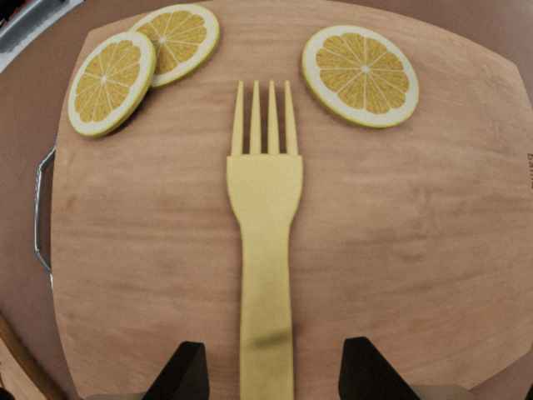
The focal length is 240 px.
Q: In this wrist-cam shot, is the lemon slice at (363, 69) on the left or the right side of the fingers?
A: From what I can see, right.
Q: Pixel (221, 67) left of the gripper?
A: Yes.
Q: Q: in the gripper's frame, how should the end effector translate to align with pixel (521, 187)? In centimeters, please.
A: That's 16cm right and 6cm up.
Q: For alignment with pixel (30, 192), is a left correction of the hand required?
A: Yes.
Q: Suppose you drive the end effector forward by 5cm. Would you still come up short of the lemon slice at (363, 69)?
A: No.
